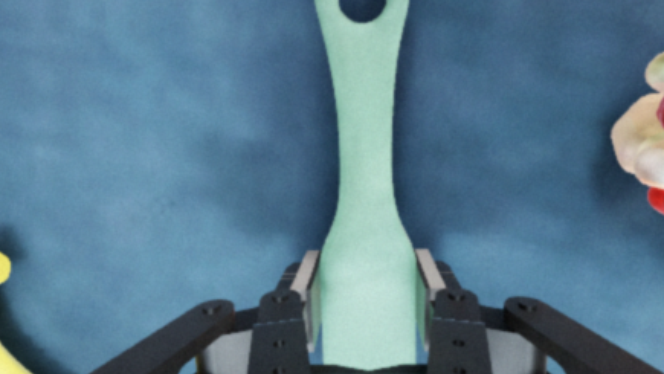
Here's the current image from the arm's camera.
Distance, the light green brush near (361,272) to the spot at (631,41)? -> It's about 136 millimetres.
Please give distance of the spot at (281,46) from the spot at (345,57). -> Approximately 39 millimetres.
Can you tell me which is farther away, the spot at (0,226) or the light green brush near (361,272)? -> The farther one is the spot at (0,226).
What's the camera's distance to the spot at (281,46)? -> Around 149 millimetres.
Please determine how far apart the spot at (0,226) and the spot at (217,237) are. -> approx 96 millimetres
